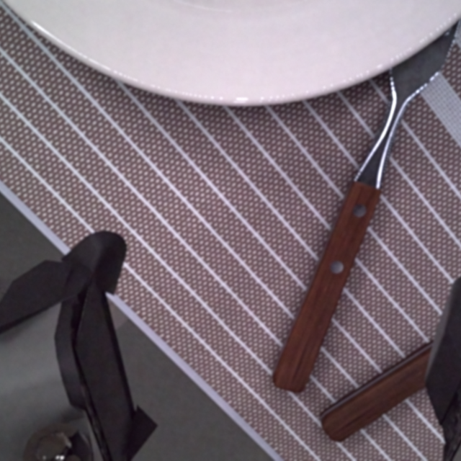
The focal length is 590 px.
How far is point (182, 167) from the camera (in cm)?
24.6
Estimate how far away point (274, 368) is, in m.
0.267
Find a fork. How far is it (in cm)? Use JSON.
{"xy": [346, 239], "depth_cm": 24.7}
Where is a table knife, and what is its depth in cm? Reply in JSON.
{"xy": [405, 376], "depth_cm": 26.5}
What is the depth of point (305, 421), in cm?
28.1
